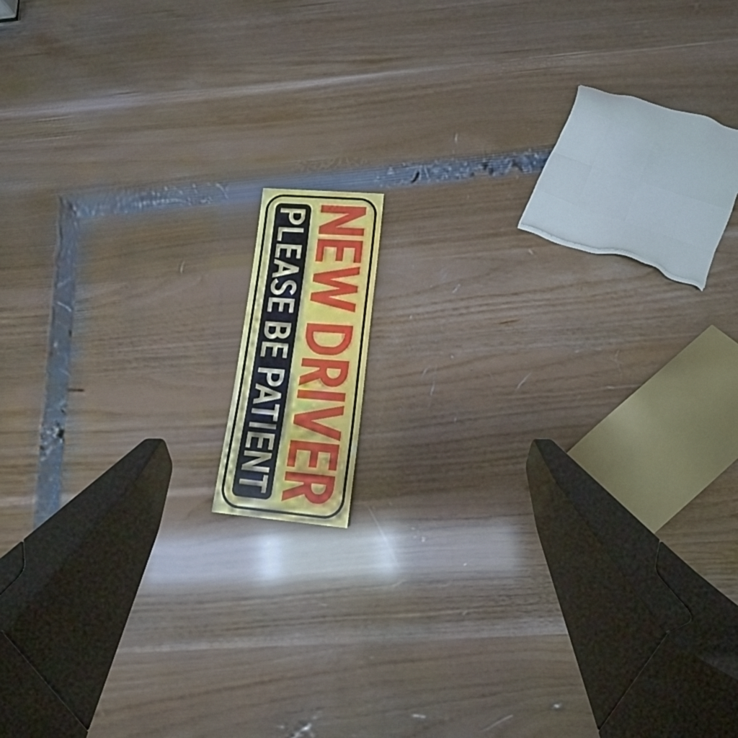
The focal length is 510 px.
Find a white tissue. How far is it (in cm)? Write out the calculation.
Location: (672, 224)
Opposite edges: (551, 153), (730, 212)
Span in pixels = √((730 - 551)² + (212 - 153)²) = 188 px
Actual span ≈ 14.6 cm
Distance from the camera = focal length × actual span / span in pixels = 510 × 14.6 / 188 = 39.6 cm
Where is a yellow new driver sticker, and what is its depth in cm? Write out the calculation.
Location: (296, 372)
Opposite edges: (279, 520), (319, 191)
Span in pixels = √((319 - 279)² + (520 - 191)²) = 331 px
Actual span ≈ 26.5 cm
Distance from the camera = focal length × actual span / span in pixels = 510 × 26.5 / 331 = 40.8 cm
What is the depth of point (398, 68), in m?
0.450
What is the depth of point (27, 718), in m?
0.080
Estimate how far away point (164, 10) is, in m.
0.478
